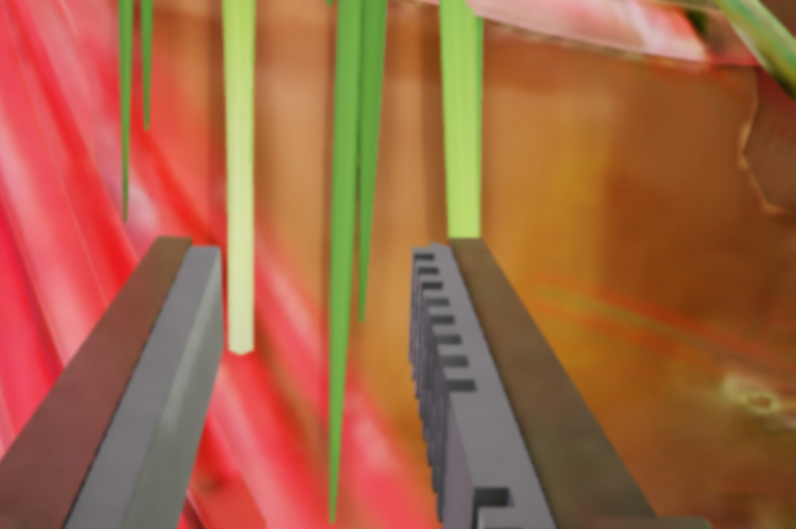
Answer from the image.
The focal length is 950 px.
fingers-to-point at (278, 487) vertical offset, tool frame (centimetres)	8.6 down
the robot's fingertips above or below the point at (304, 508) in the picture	above
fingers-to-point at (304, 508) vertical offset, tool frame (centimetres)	9.1 down
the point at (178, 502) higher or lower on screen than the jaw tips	lower
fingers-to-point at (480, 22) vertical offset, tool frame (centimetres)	1.6 up
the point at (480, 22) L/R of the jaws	right
